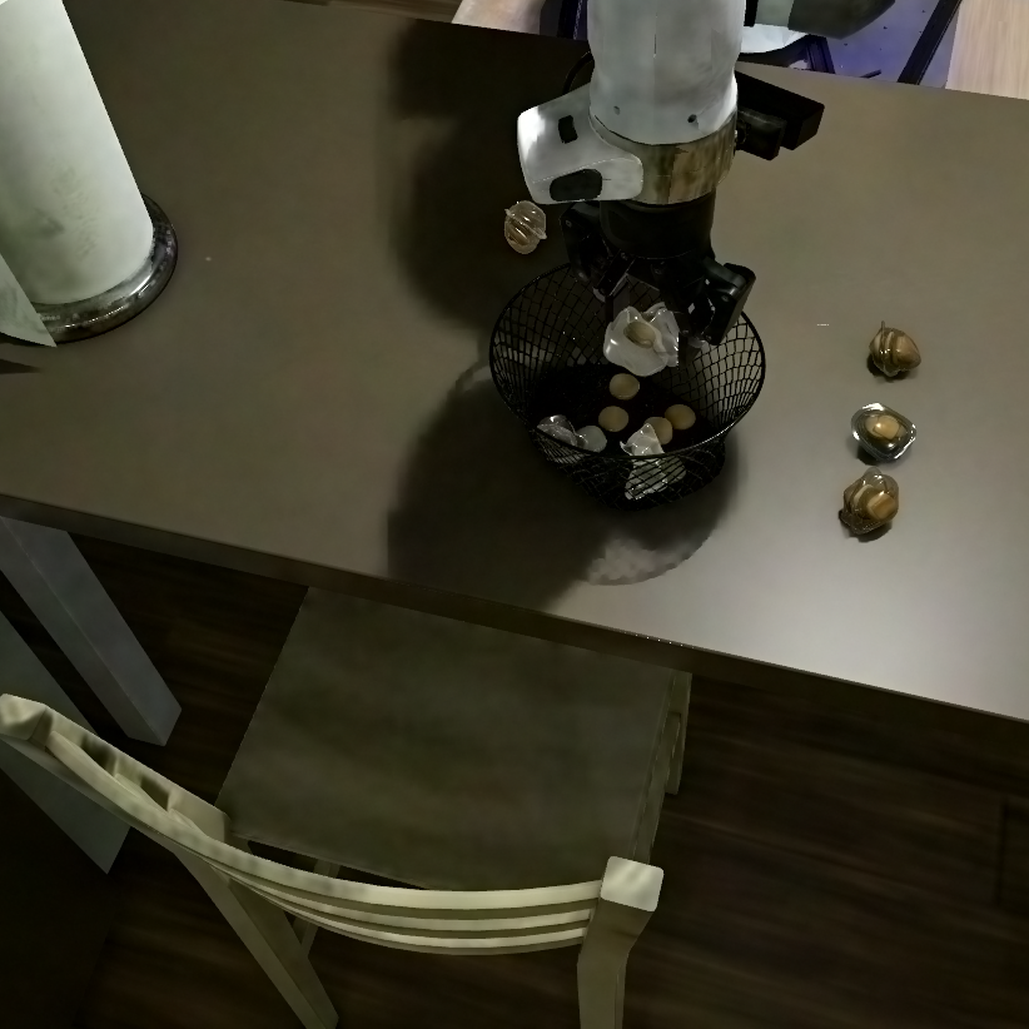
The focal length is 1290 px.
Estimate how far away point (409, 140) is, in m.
1.240
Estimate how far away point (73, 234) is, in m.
1.045
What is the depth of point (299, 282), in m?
1.133
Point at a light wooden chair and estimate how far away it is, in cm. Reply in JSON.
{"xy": [517, 726], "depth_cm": 118.3}
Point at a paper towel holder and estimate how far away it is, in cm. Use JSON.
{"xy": [160, 271], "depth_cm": 112.6}
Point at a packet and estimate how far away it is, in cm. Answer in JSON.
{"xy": [899, 432], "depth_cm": 97.6}
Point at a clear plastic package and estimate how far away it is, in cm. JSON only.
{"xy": [860, 498], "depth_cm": 94.0}
